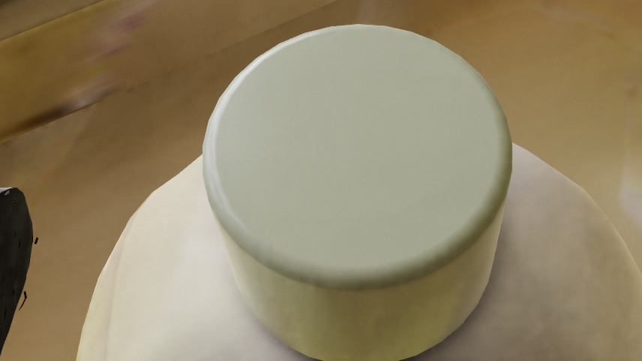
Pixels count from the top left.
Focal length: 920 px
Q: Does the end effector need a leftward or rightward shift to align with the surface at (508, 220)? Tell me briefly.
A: Right for the surface at (508, 220).
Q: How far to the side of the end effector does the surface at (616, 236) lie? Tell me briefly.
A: Best guess: 4.4 cm right.
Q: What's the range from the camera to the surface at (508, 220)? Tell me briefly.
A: About 13.0 cm from the camera.
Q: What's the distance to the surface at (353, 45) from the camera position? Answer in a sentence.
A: I'd estimate 11.2 cm.
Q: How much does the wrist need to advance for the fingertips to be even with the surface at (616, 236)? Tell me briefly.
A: 2.1 cm from the fingertips.
